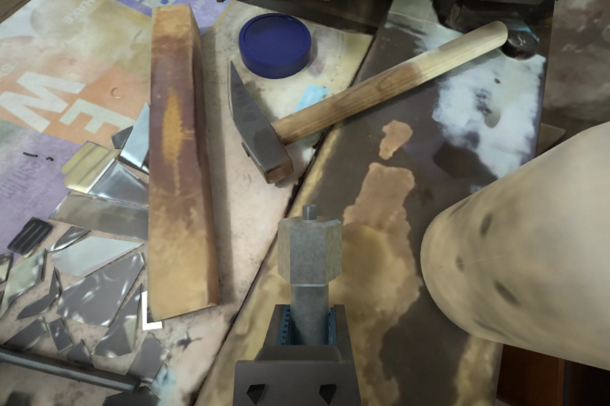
> Tell me whether the blue jar lid is above or below the gripper axis in the wrist view, and how far. Tell me briefly.
0.201 m up in the tool frame.
> For the fingers to point straight at the brown wooden bar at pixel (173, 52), how much horizontal and vertical travel is needed? Answer in a sentence.
The offset is 0.138 m to the left and 0.180 m up.
> How far is the hammer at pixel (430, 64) from me, looking through this camera? Answer in a sentence.
It's about 0.275 m away.
